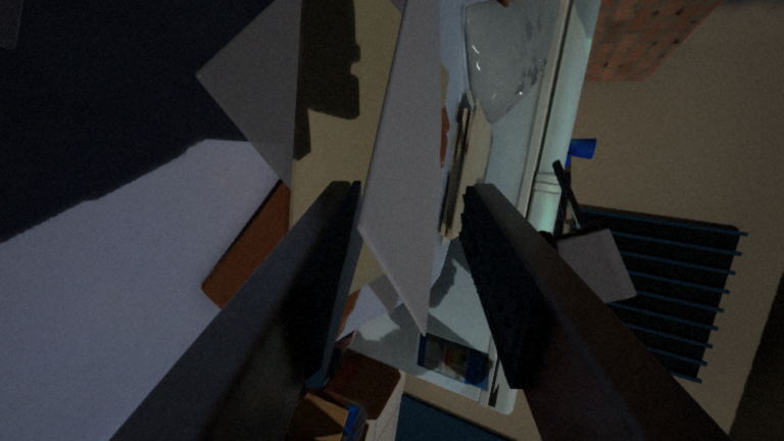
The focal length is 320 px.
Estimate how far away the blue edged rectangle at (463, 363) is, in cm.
73.6
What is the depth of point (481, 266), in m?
0.072
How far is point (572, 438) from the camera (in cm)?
3.6
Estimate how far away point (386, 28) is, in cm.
18.5
